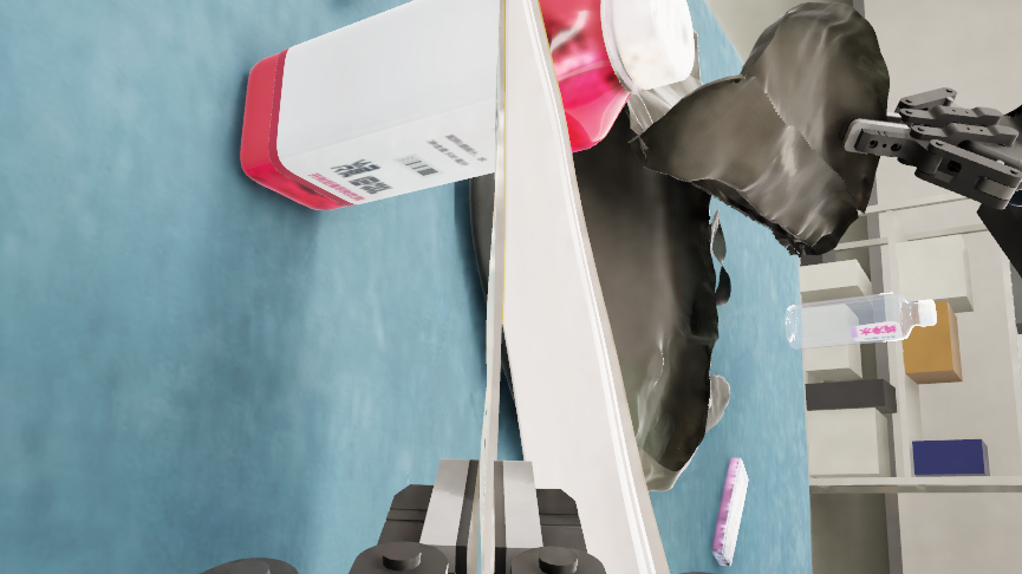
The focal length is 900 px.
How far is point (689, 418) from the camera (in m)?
0.76
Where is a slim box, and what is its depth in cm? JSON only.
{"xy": [727, 546], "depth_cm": 83.9}
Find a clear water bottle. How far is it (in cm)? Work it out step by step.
Location: (835, 331)
Endpoints: (849, 297), (854, 344)
Span in the image = √((854 - 849)² + (344 - 297)²) = 47 px
Physical span ≈ 5.8 cm
Depth = focal length × physical span / span in the image = 900 × 5.8 / 47 = 111.1 cm
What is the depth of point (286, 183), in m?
0.39
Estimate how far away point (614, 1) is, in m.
0.30
